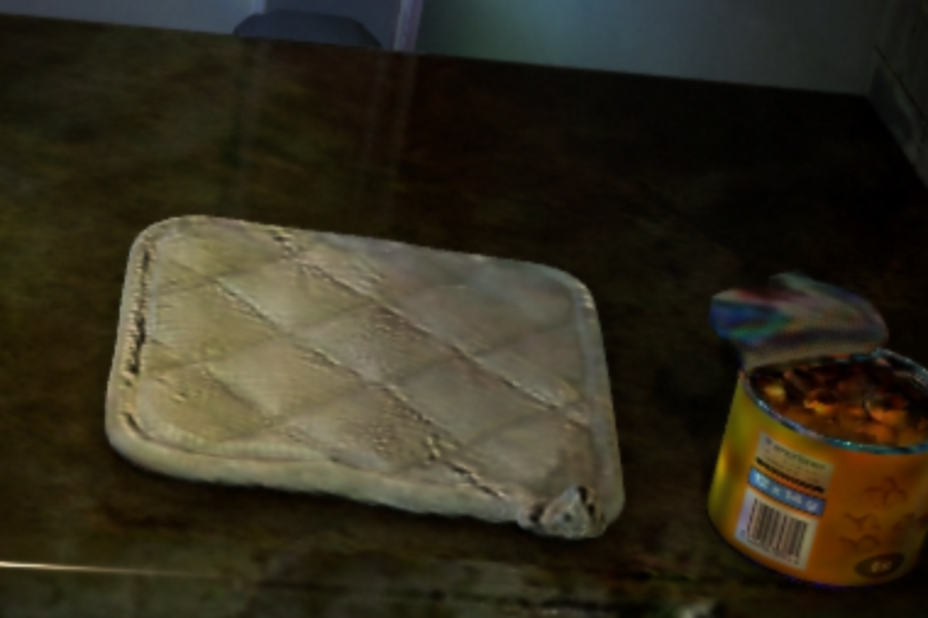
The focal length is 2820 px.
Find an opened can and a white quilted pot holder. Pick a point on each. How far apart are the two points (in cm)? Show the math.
Opened can: at (816, 501), depth ~ 102.8 cm
White quilted pot holder: at (252, 399), depth ~ 107.8 cm
Difference across the image ~ 21.1 cm
Depth difference = 107.8 - 102.8 = 5.0 cm
Total distance = sqrt(difference across the image**2 + depth difference**2) = sqrt(21.1**2 + 5.0**2) = 21.7 cm
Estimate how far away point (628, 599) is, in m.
1.03
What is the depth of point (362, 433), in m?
1.06
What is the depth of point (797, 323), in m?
1.07
